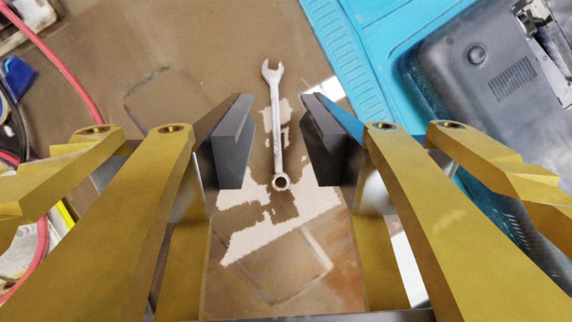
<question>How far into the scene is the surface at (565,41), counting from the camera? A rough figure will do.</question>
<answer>approximately 5in</answer>
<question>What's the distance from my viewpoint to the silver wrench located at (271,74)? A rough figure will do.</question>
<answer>approximately 6in</answer>
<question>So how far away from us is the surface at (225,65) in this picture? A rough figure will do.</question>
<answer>approximately 6in</answer>
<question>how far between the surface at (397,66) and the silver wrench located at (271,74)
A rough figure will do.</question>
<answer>approximately 4in</answer>
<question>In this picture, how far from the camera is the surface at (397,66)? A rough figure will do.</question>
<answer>approximately 6in</answer>
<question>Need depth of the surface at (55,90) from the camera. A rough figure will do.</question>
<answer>approximately 6in</answer>
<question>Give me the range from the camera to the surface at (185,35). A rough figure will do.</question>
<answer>approximately 6in</answer>
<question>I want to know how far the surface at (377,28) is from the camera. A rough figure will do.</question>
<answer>approximately 6in</answer>
